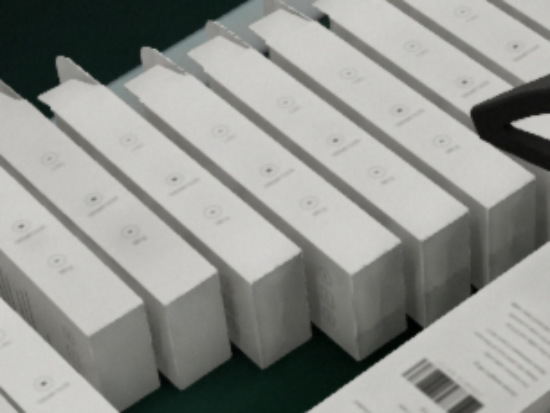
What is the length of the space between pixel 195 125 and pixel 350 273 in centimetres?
12.7

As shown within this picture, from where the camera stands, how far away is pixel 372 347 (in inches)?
34.38

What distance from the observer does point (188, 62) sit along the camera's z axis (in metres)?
1.036

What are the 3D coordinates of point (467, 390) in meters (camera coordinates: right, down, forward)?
(0.080, 0.076, 0.780)

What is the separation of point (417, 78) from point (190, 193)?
13.0cm

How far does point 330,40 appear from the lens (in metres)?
0.946

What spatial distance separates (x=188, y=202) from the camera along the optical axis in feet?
2.861

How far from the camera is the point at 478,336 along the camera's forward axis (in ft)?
2.626

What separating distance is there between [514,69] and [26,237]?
0.822ft

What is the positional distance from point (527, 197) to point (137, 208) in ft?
0.591

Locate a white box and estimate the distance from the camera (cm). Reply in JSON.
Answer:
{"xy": [439, 386], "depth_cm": 78.3}

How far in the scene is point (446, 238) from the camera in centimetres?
85.3

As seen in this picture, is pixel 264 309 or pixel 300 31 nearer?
pixel 264 309

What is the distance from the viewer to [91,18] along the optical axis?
1.093 metres

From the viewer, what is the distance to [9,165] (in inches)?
35.67

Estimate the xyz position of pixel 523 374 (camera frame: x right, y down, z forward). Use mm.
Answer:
(104, 70, 784)
